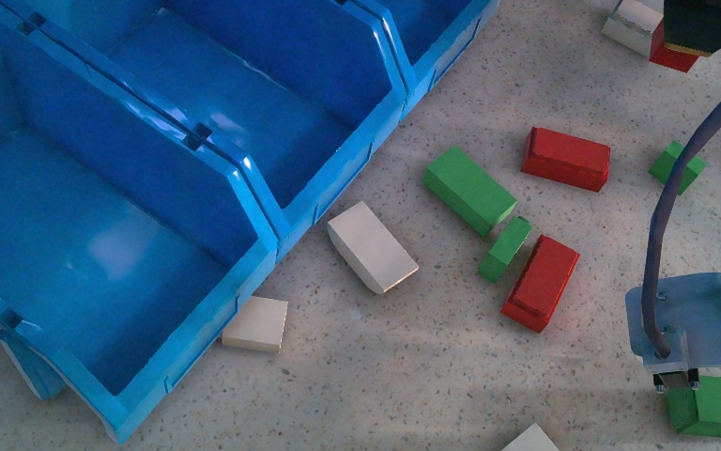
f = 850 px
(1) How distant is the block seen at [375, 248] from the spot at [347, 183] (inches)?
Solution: 2.1
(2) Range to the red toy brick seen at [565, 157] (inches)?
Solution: 25.5
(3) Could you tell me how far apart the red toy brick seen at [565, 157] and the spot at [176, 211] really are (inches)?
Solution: 11.6
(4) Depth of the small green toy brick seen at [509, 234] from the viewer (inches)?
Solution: 23.6
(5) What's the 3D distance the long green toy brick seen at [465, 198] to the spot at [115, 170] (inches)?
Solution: 9.8
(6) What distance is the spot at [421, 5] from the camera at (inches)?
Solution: 28.9
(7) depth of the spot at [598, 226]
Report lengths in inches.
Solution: 25.6
